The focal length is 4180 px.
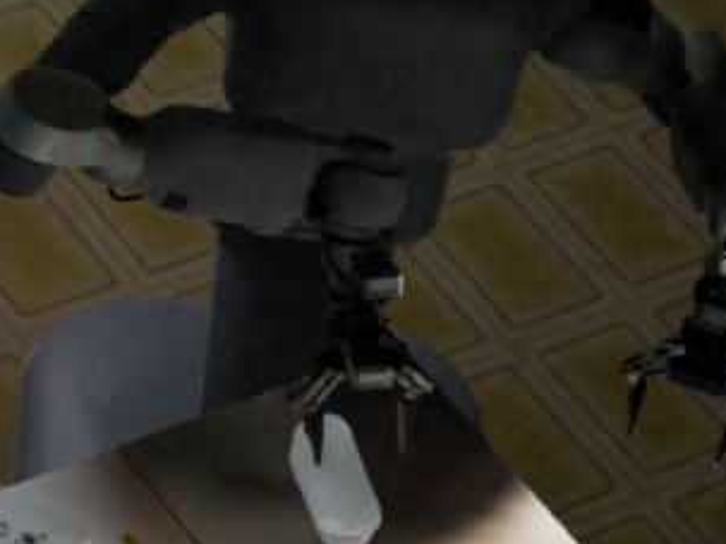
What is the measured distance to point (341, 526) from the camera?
4.25m

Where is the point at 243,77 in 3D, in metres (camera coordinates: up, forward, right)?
(0.199, 4.287, -0.123)

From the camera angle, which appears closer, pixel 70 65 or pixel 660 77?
pixel 70 65

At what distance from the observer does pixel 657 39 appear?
14.461 ft

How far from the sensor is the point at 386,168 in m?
4.15

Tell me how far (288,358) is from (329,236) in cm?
73.6

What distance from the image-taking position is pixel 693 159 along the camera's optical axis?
439.8 centimetres

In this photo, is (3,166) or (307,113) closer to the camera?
(3,166)

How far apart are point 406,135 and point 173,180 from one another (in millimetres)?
360

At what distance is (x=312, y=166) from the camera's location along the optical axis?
4126mm

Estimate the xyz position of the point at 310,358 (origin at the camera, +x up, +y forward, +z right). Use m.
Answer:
(-0.101, 4.916, -0.062)

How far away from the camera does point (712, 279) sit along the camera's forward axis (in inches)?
167.37

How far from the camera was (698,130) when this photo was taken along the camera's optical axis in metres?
4.44

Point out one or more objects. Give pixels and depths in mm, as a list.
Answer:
- clear tray [39,523]: 4220 mm
- white glasses case [348,521]: 4253 mm

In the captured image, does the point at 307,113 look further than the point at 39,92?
Yes

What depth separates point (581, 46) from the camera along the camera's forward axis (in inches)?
168.47

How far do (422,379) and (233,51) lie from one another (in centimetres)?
38.8

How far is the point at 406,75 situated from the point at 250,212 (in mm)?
271
